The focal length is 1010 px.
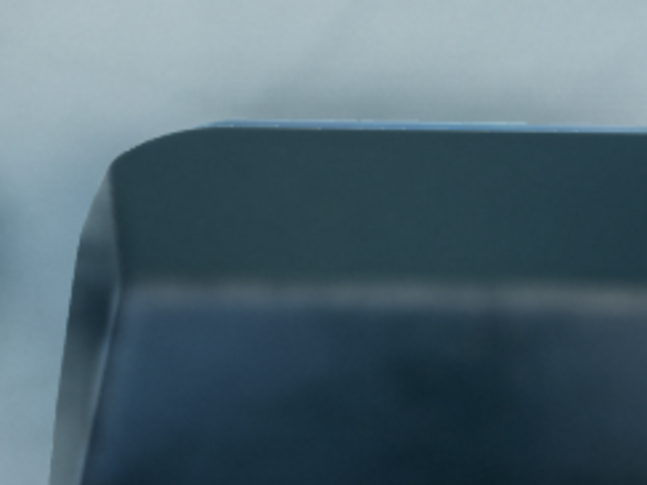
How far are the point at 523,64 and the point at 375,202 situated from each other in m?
0.065

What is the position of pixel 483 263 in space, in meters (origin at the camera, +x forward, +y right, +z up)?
(0.099, 0.016, -0.002)

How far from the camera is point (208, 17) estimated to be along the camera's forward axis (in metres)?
0.164

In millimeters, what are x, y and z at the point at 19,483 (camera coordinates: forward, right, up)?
(212, -61, -49)

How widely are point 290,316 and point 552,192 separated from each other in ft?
0.105

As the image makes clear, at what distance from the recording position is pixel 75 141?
0.578 feet

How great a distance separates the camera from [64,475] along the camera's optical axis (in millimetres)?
106

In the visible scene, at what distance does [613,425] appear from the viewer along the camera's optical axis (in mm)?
94

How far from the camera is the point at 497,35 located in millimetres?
160

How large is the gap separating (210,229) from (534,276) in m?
0.033

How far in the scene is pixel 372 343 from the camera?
97 millimetres

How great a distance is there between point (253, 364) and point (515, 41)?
0.277 ft

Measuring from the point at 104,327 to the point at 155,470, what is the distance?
0.015 metres

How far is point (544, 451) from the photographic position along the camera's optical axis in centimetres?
9.4

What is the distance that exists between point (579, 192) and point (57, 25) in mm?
96

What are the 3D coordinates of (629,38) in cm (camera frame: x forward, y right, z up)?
(15.8, 4.9, 3.3)

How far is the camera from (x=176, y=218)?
108 mm

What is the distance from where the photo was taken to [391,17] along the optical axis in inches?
6.32
